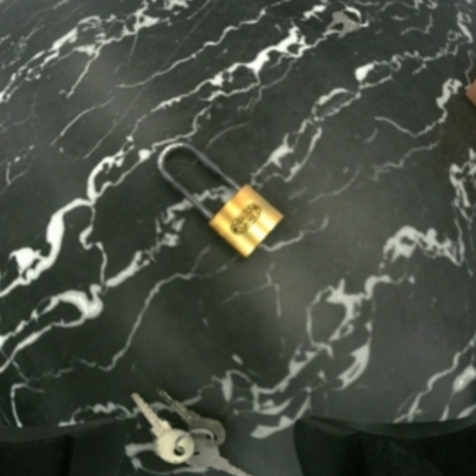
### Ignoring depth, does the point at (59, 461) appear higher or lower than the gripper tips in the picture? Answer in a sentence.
In the picture, the point at (59, 461) appears lower than the gripper tips.

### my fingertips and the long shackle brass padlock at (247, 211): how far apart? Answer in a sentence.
From the end effector fingertips to the long shackle brass padlock it is 3.7 inches.

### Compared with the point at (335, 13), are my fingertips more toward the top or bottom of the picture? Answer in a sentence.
The fingertips are closer to the bottom edge than the point at (335, 13).

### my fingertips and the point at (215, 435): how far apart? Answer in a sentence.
From the end effector fingertips to the point at (215, 435) it is 2.6 inches.

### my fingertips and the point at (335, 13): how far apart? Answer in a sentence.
From the end effector fingertips to the point at (335, 13) it is 11.1 inches.

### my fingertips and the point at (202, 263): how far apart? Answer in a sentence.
From the end effector fingertips to the point at (202, 263) it is 3.2 inches.

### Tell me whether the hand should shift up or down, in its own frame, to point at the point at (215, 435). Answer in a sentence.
For pointing at the point at (215, 435), the required vertical shift in the gripper frame is down.

